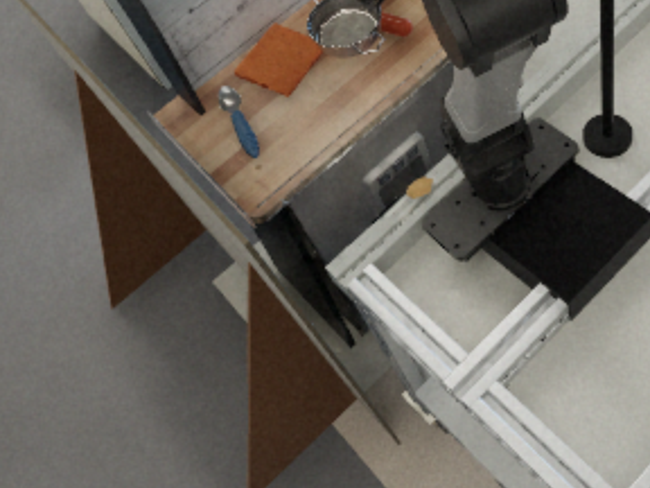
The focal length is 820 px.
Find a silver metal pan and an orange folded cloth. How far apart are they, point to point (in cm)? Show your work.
Silver metal pan: pixel (328, 19), depth: about 109.3 cm
Orange folded cloth: pixel (274, 50), depth: about 116.1 cm
Gap in the image plane: about 8.8 cm
Depth gap = 116.1 - 109.3 = 6.8 cm
Total distance = sqrt(gap in the image plane^2 + depth gap^2) = sqrt(8.8^2 + 6.8^2) = 11.1 cm
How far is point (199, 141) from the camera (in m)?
1.108
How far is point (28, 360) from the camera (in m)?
1.576
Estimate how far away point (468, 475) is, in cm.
126.5
